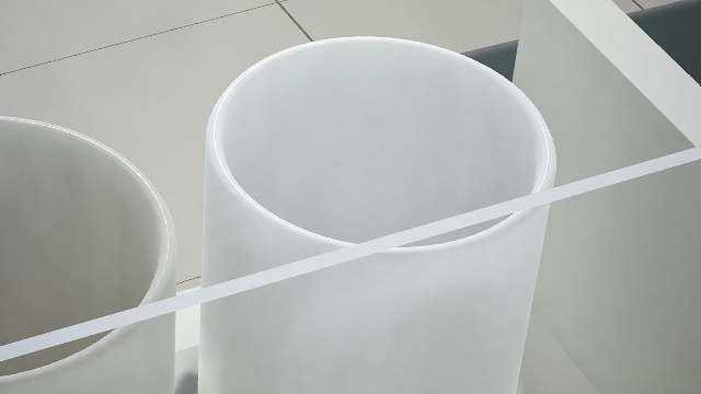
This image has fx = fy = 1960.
What's the camera depth reading for the spot at x=653, y=238? In m, please.
0.50
Depth of the spot at x=230, y=26 from the viewer? In m, please.
2.72
Can you estimate how far the spot at x=653, y=238 is from the spot at x=108, y=99? In m, please.
2.12
How far does the spot at x=230, y=26 sit from the spot at x=173, y=162? In m, please.
0.31
